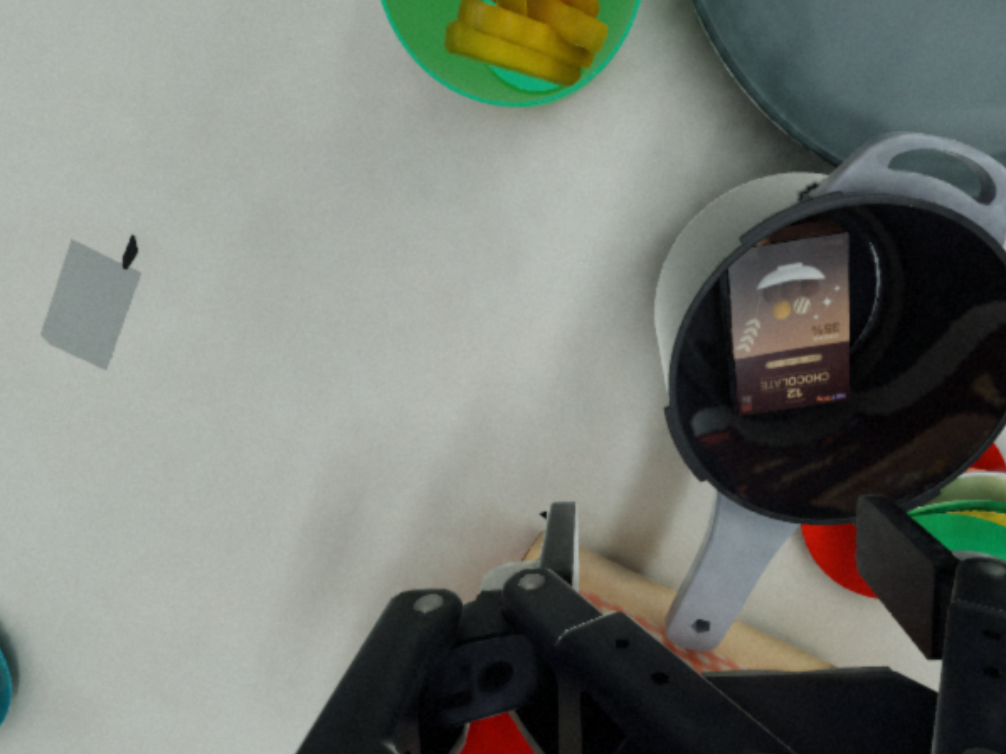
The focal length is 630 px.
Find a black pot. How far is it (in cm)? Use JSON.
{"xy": [905, 268], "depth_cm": 25.7}
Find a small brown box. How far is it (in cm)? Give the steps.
Location: (761, 297)
Edges: (721, 319), (849, 315)
Size in the image = √((849 − 721)² + (319 − 315)²) = 128 px
True size ≈ 5.0 cm
Distance from the camera = focal length × true size ÷ size in the image = 630 × 5.0 ÷ 128 = 24.6 cm
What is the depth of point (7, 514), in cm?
30.4
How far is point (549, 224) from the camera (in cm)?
27.3
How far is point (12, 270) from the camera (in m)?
0.278
